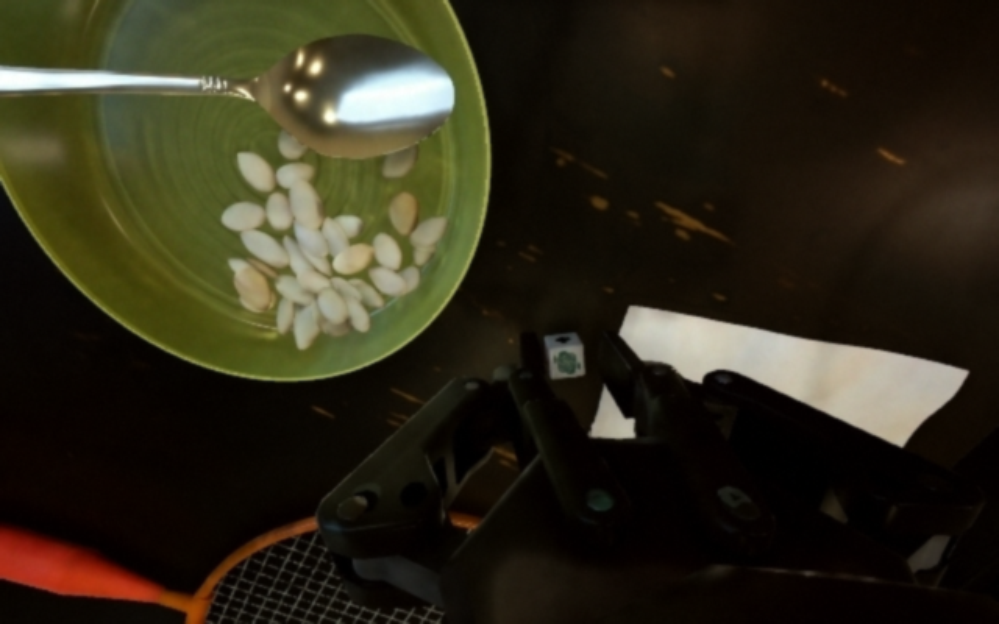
- fingertips → the pumpkin seed at (245, 220): 15.2 centimeters
- the silver spoon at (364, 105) from gripper fingertips: 13.2 centimeters
- point (94, 538) side relative to gripper (left/right): left
- pre-approach TCP alignment for point (729, 175): right by 6.7 centimeters, then up by 7.6 centimeters
- point (746, 39) side relative to gripper (left/right): right
- Gripper-view vertical move to point (94, 538): down
